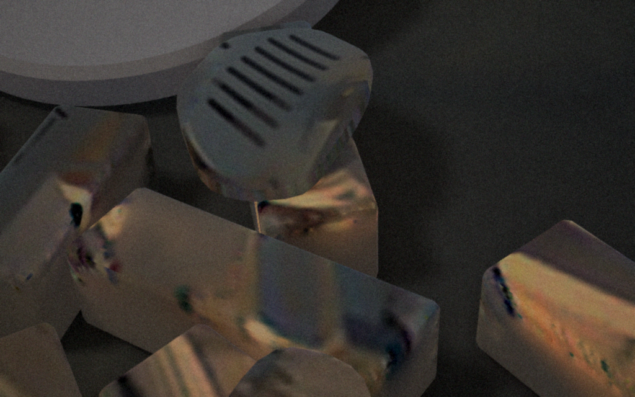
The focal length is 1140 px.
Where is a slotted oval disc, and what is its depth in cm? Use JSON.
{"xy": [296, 79], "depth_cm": 32.5}
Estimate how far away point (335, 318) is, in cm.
25.8
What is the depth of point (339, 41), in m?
0.34
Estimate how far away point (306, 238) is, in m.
0.29
